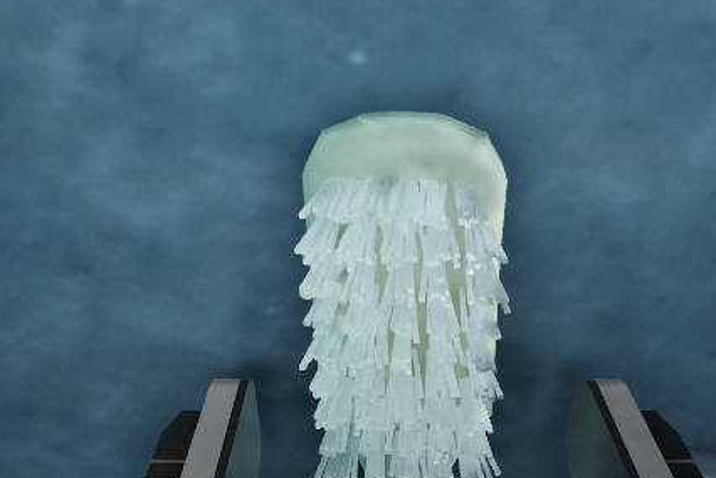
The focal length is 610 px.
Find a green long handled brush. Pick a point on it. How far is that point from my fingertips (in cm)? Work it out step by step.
Where the fingertips would meet: at (414, 419), depth ~ 11.4 cm
Green long handled brush: at (399, 283), depth ~ 9.7 cm
Ahead = object depth - fingertip depth = 9.7 - 11.4 = -1.7 cm
Right of the fingertips ~ -0.4 cm
Down from the fingertips ~ -2.7 cm
Straight-line distance = sqrt(ahead**2 + right**2 + down**2) = sqrt((-1.7)**2 + (-0.4)**2 + (-2.7)**2) = 3.2 cm
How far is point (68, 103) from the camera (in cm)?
9.9
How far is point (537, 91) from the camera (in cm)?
9.8
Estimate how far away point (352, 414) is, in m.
0.126
